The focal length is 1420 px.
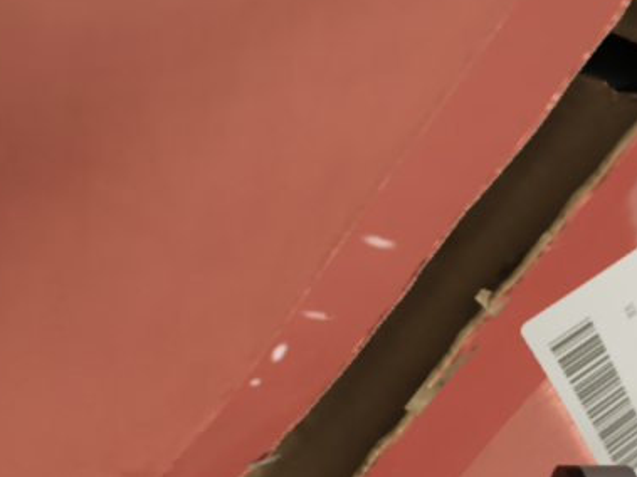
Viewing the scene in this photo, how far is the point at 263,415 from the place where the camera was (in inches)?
11.21

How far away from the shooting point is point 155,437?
10.87 inches

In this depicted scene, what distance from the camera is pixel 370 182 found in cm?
25.3

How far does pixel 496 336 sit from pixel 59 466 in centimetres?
8.9

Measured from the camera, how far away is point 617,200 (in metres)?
0.271

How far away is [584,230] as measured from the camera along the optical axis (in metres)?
0.273

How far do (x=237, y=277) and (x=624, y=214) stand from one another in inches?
2.94

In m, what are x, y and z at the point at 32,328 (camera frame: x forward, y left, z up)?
(0.249, 0.051, -0.016)

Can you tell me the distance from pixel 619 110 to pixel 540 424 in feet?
0.230

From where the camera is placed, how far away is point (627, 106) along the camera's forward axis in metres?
0.294

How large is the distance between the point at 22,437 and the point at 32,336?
0.026 meters

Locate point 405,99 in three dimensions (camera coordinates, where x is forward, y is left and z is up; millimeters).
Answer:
(244, -15, 23)

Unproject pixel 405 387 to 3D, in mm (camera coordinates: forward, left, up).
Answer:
(325, -20, -34)

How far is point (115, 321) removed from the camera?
9.97 inches

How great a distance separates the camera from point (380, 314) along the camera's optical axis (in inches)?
10.92

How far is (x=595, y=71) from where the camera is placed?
31.5cm

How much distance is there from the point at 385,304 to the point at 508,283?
0.023m
